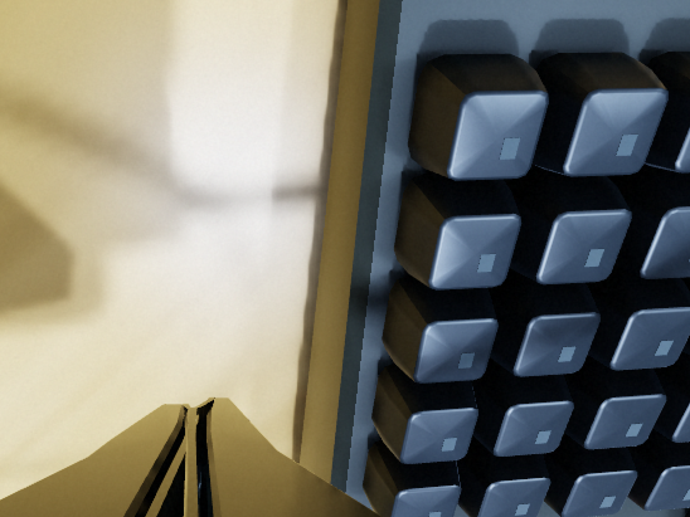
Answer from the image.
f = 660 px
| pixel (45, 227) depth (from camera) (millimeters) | 129 |
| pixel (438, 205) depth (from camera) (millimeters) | 112 |
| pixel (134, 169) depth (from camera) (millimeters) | 128 |
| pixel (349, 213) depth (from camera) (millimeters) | 126 |
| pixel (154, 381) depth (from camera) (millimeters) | 158 |
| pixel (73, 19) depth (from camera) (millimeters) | 110 |
